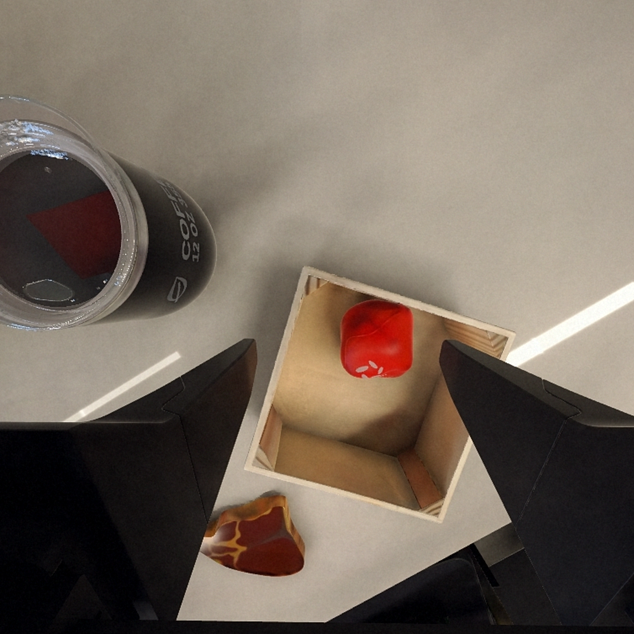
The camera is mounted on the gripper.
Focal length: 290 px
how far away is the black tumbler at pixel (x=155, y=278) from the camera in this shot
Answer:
5.3 inches
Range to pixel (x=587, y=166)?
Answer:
8.8 inches
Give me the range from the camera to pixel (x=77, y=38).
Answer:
8.2 inches
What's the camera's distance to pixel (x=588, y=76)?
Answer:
8.5 inches
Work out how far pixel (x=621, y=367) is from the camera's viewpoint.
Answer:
9.7 inches
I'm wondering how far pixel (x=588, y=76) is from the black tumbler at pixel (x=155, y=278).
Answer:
12.9 inches
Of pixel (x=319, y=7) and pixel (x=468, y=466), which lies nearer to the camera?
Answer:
pixel (x=319, y=7)
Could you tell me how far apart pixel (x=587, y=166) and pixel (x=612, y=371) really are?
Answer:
6.6 inches
